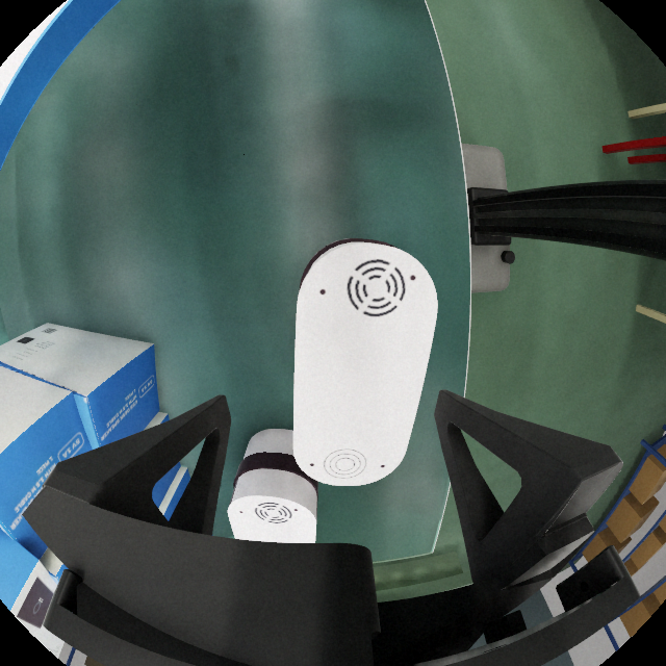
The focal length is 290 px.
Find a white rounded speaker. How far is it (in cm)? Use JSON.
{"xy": [382, 343], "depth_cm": 16.3}
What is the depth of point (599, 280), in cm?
99.8
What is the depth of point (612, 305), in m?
1.04
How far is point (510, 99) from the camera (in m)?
0.75
